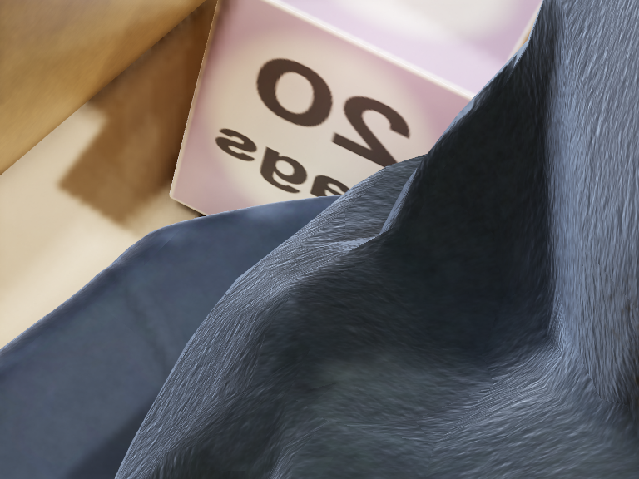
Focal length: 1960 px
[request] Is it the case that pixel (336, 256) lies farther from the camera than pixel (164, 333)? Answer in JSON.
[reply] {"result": false}
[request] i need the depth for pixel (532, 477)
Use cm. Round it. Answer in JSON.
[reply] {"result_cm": 21}
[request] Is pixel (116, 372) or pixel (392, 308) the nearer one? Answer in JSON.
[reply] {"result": "pixel (392, 308)"}
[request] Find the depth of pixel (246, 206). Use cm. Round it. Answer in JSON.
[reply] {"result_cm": 45}
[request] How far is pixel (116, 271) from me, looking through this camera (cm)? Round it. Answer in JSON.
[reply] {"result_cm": 41}
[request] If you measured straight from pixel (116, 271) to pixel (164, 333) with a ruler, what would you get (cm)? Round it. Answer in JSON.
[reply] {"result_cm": 2}
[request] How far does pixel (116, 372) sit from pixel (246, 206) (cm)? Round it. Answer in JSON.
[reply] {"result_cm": 6}
